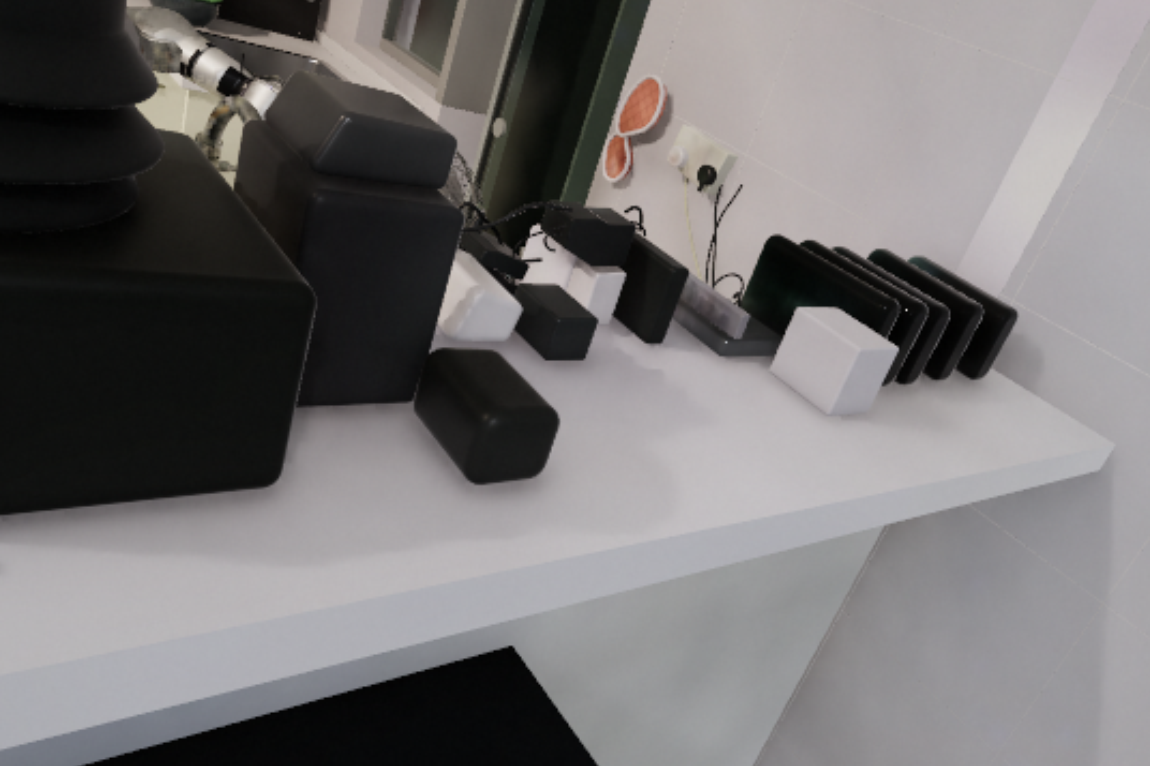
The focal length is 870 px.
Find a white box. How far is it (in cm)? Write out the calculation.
Location: (816, 350)
Opposite edges: (783, 337), (880, 386)
Apparent span = √((880 − 783)² + (386 − 337)²) = 109 px
Physical span ≈ 11.1 cm
Distance = focal length × physical span / apparent span = 870 × 11.1 / 109 = 88.6 cm
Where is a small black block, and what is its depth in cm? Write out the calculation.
Location: (543, 333)
Opposite edges: (515, 291), (587, 352)
Apparent span = √((587 − 515)² + (352 − 291)²) = 94 px
Physical span ≈ 8.4 cm
Distance = focal length × physical span / apparent span = 870 × 8.4 / 94 = 77.7 cm
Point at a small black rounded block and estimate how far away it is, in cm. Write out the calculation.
Location: (488, 436)
Opposite edges: (428, 356), (538, 474)
Apparent span = √((538 − 428)² + (474 − 356)²) = 161 px
Physical span ≈ 10.5 cm
Distance = focal length × physical span / apparent span = 870 × 10.5 / 161 = 56.7 cm
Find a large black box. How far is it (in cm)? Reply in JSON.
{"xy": [91, 357], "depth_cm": 38.0}
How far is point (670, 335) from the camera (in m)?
0.92
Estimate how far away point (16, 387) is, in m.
0.37
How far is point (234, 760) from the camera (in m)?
0.71
